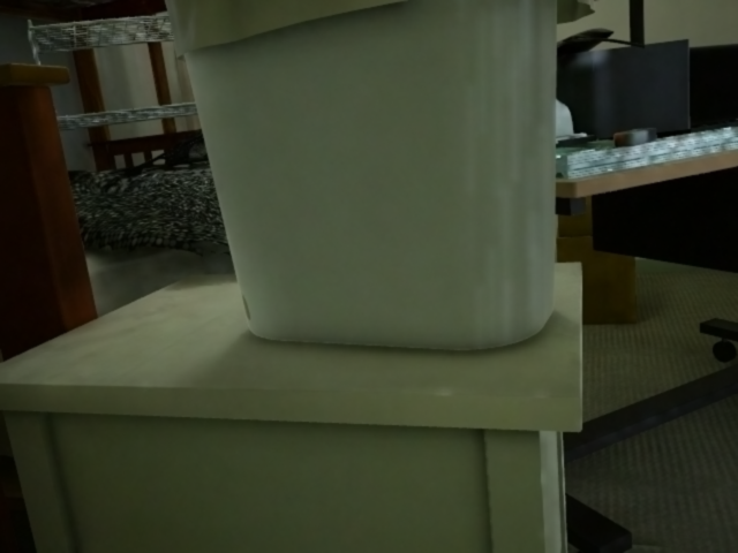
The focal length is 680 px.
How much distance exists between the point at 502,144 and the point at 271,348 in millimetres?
203

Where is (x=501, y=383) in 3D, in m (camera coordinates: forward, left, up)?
(0.366, -0.071, -0.057)

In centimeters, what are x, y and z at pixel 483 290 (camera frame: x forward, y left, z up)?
(40.4, -6.8, -0.9)

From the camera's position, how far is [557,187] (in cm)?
101.5

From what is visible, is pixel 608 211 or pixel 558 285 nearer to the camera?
pixel 558 285

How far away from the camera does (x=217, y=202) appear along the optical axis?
987mm

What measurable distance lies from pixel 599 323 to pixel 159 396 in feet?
7.636

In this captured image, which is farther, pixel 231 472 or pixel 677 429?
pixel 677 429

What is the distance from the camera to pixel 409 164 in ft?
1.293

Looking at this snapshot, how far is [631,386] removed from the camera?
77.40 inches

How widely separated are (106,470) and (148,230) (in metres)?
0.311

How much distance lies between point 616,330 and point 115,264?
2071 mm

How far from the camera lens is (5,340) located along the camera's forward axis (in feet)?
1.901

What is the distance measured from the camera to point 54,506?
0.477 metres

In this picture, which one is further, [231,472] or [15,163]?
[15,163]

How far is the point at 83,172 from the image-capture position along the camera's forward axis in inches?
41.05

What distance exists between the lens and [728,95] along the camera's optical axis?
4.452 feet
